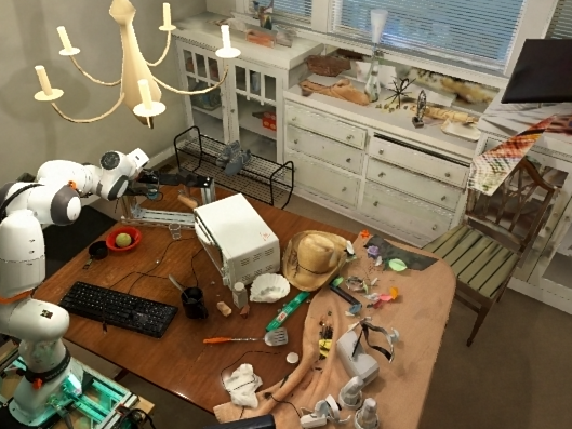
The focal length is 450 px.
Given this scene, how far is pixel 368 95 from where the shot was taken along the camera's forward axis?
2908 mm

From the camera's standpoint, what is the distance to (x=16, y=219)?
3.904ft

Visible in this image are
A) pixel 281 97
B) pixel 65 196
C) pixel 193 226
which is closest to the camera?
pixel 65 196

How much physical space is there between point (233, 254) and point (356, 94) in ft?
5.312

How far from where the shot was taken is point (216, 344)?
1.655 meters

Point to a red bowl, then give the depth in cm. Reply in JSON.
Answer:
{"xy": [111, 240], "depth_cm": 202.1}

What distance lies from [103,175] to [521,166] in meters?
2.034

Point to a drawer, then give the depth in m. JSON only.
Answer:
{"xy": [300, 116], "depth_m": 3.127}

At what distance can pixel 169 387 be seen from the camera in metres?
1.528

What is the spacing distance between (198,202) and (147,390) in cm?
106.8

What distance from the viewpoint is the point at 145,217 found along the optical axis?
214.0 centimetres

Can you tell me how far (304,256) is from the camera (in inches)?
71.99

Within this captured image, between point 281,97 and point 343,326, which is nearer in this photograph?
point 343,326

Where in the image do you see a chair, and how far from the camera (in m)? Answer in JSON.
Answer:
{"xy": [466, 246], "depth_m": 2.526}

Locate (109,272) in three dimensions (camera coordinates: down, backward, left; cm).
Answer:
(24.6, -192.0, 74.5)

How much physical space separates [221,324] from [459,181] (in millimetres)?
1692

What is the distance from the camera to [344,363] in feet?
5.129

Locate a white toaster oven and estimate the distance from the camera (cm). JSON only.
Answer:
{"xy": [236, 246], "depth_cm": 175.2}

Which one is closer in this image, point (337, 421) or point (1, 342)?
point (337, 421)

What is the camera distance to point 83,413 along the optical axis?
4.835 feet

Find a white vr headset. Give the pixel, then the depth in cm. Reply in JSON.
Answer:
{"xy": [348, 359], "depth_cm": 153.3}

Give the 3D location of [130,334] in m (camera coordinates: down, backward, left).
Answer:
(0.446, -1.687, 0.578)
